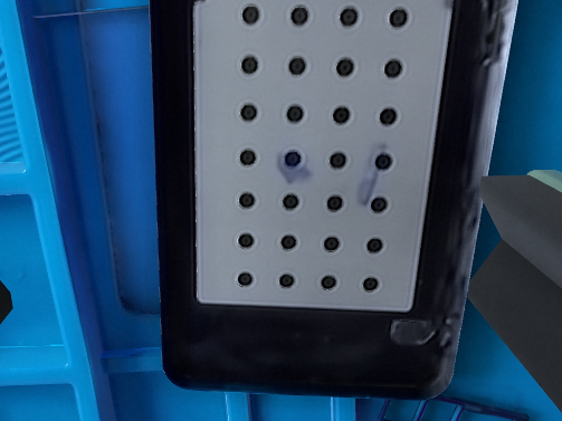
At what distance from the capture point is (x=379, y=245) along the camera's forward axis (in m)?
0.131

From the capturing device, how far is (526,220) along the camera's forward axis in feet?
0.246

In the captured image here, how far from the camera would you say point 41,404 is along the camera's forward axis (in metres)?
0.152

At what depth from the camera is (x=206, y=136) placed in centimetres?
12.0

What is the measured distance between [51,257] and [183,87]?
0.050 meters

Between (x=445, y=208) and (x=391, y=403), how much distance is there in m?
0.059

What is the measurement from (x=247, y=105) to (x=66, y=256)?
5.5 centimetres

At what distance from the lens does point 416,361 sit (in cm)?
14.2

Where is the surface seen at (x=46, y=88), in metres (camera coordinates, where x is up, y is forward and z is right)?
(0.027, 0.119, -0.052)

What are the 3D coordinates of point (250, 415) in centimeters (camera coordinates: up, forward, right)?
(-5.7, 15.3, -0.8)

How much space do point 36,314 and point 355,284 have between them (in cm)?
8.3

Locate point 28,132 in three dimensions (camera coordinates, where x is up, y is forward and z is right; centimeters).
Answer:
(1.7, 11.6, -5.5)

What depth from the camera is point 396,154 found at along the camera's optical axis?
123 millimetres

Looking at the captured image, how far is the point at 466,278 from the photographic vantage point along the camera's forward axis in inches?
5.13

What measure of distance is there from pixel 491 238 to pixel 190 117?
0.254ft

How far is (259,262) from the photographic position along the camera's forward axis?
131mm

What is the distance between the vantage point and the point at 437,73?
11.7cm
